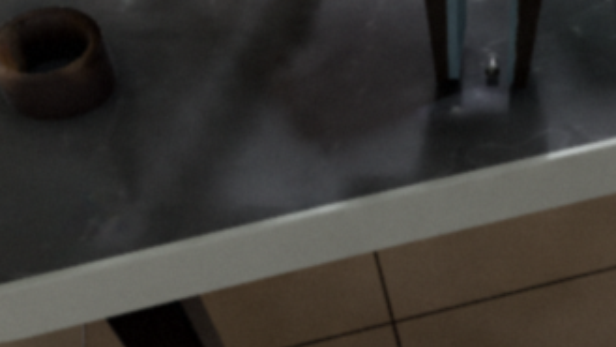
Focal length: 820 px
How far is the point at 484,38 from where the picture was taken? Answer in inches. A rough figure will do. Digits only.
11
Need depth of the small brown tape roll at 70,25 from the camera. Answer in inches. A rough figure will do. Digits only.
12
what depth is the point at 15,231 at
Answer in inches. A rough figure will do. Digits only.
10
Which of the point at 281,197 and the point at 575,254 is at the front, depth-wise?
point at 281,197
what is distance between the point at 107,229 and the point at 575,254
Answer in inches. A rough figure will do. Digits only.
36
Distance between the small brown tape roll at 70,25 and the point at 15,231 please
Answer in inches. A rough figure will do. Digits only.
3
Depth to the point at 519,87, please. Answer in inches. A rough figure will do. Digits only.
10
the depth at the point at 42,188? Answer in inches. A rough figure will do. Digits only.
11
